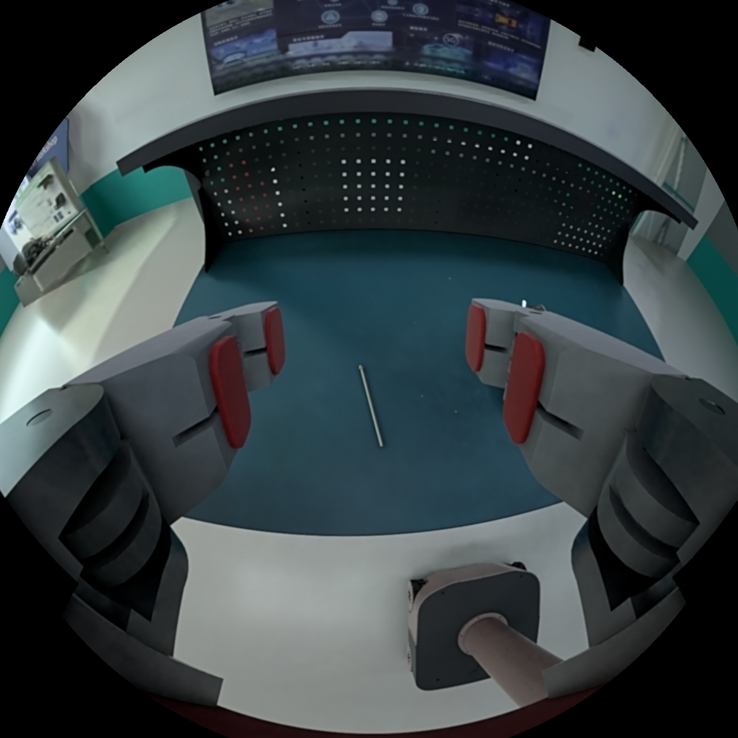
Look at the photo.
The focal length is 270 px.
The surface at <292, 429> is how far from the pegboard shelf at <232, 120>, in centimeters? That's roughly 54.8 centimeters.
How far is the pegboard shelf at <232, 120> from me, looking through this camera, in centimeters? 27.4 centimeters from the camera.
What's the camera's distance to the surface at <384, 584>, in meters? Around 0.886 meters.
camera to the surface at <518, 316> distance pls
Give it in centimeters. Maybe 8.8 centimeters.
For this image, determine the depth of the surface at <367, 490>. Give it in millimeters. 393 millimeters from the camera.
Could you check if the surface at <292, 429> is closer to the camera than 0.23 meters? No
